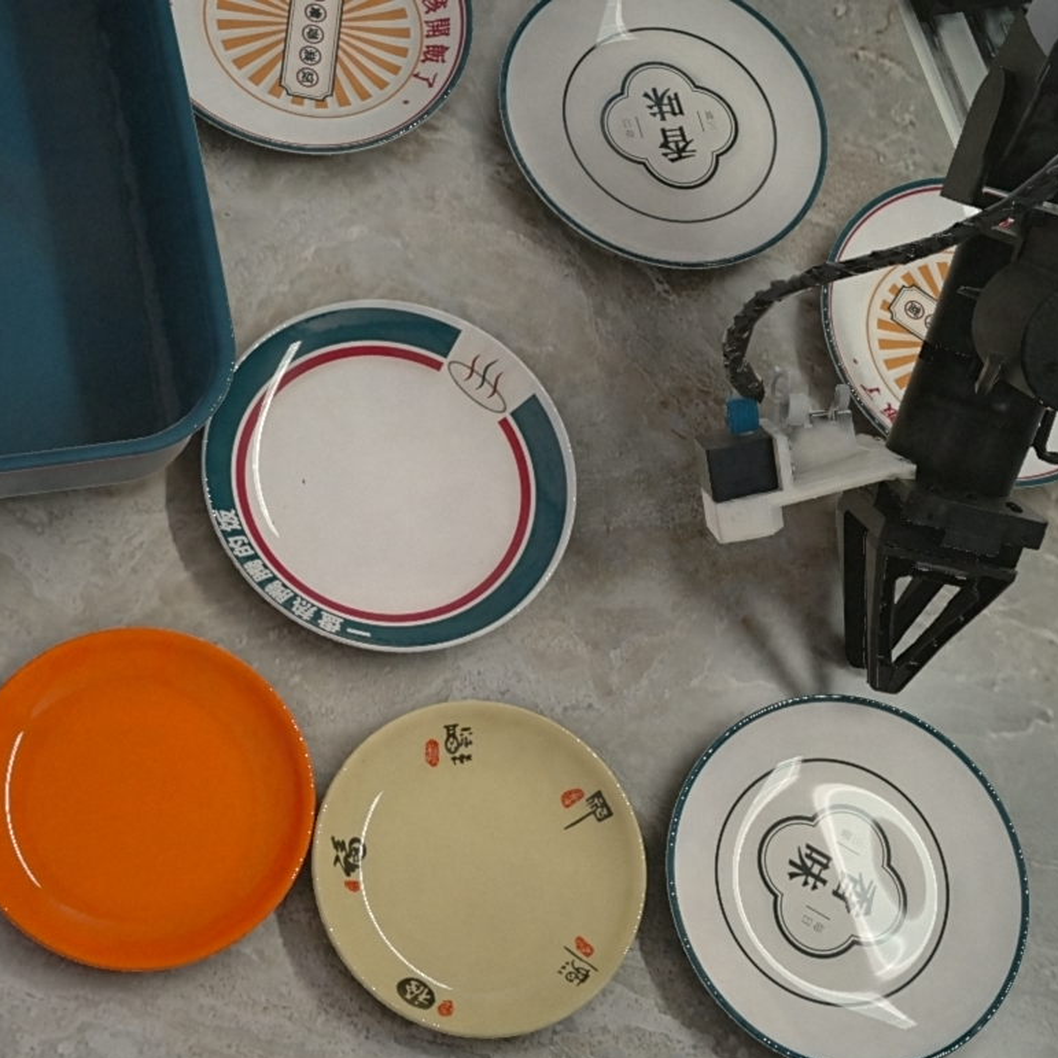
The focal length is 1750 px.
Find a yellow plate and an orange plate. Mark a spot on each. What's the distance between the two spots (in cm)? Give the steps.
Yellow plate: pixel (448, 810), depth ~ 79.6 cm
Orange plate: pixel (63, 815), depth ~ 76.1 cm
Difference across the image ~ 16.8 cm
Depth difference = 79.6 - 76.1 = 3.5 cm
Total distance = sqrt(difference across the image**2 + depth difference**2) = sqrt(16.8**2 + 3.5**2) = 17.2 cm
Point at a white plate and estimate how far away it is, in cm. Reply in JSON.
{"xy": [832, 854], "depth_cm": 82.5}
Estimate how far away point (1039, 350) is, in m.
0.682
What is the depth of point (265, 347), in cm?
82.8
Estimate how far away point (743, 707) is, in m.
0.844
